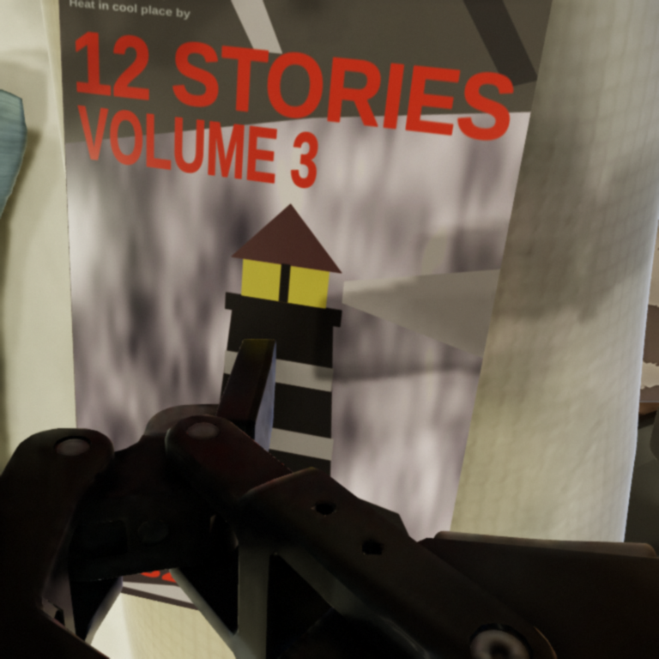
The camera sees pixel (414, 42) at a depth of 14 centimetres.
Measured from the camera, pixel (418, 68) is 14 centimetres away.
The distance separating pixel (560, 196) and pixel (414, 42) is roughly 7 centimetres.
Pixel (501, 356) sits 20 centimetres from the camera.
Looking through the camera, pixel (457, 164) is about 15 centimetres away.
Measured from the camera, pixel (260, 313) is 17 centimetres away.
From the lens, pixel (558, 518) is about 23 centimetres away.
